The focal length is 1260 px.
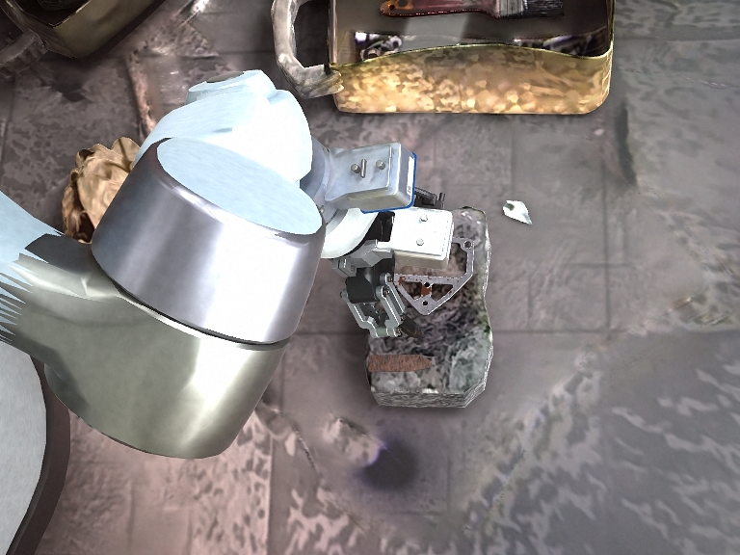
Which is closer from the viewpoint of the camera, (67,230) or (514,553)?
(514,553)

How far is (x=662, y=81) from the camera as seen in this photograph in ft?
3.994

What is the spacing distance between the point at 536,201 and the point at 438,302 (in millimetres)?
156

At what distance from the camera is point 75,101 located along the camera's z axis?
4.241 feet

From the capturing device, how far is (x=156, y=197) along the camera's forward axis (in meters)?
0.484

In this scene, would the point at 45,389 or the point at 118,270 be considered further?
the point at 45,389

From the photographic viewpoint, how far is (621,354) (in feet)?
3.727

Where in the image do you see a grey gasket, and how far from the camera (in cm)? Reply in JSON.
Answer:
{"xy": [422, 280], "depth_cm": 112.2}

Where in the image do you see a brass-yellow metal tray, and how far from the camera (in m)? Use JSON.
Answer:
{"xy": [430, 57], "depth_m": 1.168}

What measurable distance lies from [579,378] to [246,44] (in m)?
0.481

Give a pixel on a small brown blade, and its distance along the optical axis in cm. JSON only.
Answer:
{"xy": [407, 359], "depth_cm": 109.9}

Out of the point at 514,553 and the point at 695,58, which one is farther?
the point at 695,58

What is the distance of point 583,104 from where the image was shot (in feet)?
3.920

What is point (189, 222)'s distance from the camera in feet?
1.566

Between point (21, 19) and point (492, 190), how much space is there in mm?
497

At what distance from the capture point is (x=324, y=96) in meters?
1.258

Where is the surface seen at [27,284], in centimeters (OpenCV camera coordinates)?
(-13.2, 0.3, 48.5)

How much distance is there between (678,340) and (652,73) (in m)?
0.269

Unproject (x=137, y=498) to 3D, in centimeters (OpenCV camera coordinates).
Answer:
(-21.2, 20.2, 114.9)

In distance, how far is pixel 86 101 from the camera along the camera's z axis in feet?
4.236
